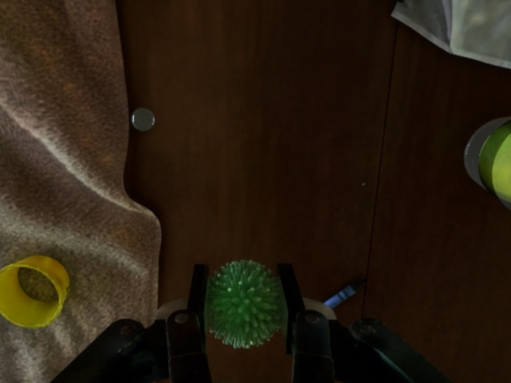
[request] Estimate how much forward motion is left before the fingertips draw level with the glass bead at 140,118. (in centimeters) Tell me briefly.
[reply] 14.0 centimetres.
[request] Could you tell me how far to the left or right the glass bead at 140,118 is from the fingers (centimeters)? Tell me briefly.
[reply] Looks like 7.7 centimetres to the left.
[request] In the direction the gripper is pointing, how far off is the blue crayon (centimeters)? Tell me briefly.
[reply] Looks like 12.5 centimetres.
